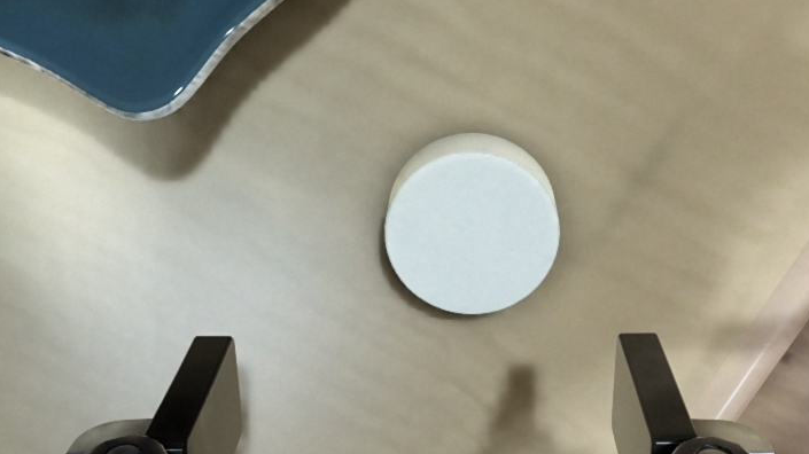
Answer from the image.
Let me know the depth of the white bottle cap. (Unit: cm) Return JSON.
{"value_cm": 24.4}
Any idea how wide the white bottle cap is, in cm? Return JSON.
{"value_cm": 4.3}
